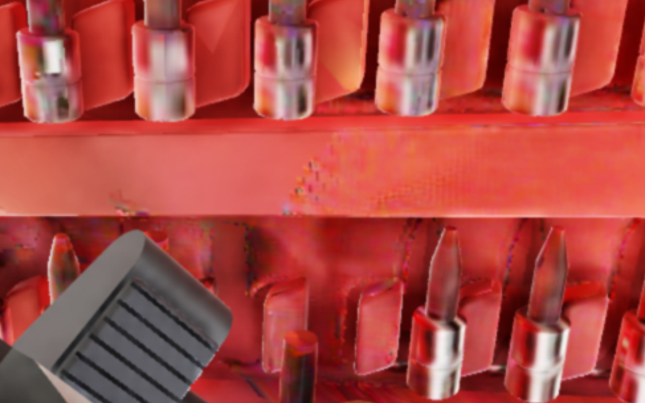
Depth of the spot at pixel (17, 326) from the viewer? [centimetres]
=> 20.1 centimetres
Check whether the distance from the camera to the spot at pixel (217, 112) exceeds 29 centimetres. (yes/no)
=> No
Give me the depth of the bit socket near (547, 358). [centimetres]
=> 17.5 centimetres
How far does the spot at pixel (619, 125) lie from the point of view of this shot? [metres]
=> 0.159 metres
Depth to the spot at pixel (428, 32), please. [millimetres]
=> 152 millimetres
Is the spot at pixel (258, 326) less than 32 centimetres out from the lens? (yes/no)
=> Yes
